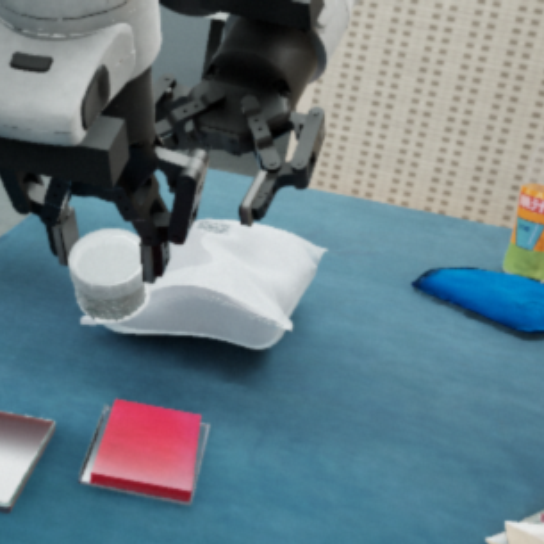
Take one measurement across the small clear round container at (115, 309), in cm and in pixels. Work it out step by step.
True size ≈ 4.7 cm
Opposite edges: (78, 306), (147, 301)
Size in pixels = √((147 − 78)² + (306 − 301)²) = 69 px
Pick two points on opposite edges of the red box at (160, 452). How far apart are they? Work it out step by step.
True size ≈ 7.9 cm
Opposite edges: (91, 439), (201, 461)
Size in pixels = √((201 − 91)² + (461 − 439)²) = 112 px
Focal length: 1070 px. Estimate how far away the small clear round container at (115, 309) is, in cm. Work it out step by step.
Depth = focal length × true size / size in pixels = 1070 × 4.7 / 69 = 72.9 cm
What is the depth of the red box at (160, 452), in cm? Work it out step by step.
Depth = focal length × true size / size in pixels = 1070 × 7.9 / 112 = 75.5 cm
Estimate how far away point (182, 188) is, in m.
0.62
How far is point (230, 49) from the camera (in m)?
0.81
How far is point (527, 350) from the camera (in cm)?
108.2
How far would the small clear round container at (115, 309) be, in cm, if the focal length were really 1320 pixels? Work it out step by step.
Depth = focal length × true size / size in pixels = 1320 × 4.7 / 69 = 89.9 cm
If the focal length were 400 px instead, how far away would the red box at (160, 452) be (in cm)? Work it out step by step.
Depth = focal length × true size / size in pixels = 400 × 7.9 / 112 = 28.2 cm
